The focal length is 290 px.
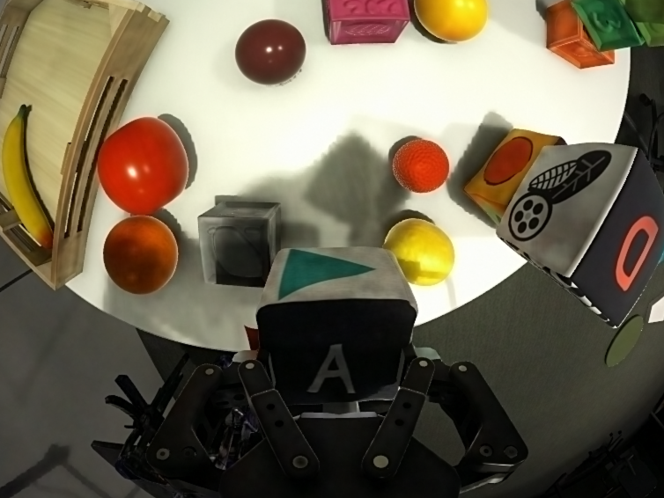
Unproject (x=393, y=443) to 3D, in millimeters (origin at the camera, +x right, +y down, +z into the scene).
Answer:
(21, 66, 82)

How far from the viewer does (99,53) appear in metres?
0.180

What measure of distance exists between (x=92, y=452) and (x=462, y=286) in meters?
1.362

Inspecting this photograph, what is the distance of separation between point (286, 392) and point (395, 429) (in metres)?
0.079

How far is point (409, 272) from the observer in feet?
0.704

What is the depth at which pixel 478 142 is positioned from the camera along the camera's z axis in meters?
0.228

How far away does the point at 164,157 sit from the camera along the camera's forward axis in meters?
0.177

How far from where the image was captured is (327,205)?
9.76 inches

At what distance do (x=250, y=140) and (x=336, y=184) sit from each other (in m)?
0.082

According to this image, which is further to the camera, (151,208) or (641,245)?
(151,208)

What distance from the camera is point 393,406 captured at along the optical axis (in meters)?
0.098

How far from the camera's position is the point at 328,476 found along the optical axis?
0.249 feet

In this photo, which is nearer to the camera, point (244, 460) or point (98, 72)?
point (244, 460)

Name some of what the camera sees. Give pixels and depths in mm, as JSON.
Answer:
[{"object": "red apple", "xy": [142, 172], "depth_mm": 167}, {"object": "orange fruit", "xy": [151, 243], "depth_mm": 204}, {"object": "grey cube", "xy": [228, 241], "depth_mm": 201}, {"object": "dark red plum", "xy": [269, 58], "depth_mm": 163}, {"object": "soft block", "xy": [356, 294], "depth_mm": 133}]

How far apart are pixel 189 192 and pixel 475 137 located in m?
0.261

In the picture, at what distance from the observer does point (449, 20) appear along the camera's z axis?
6.11 inches

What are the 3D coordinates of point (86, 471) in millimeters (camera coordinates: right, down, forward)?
(-928, 842, 589)
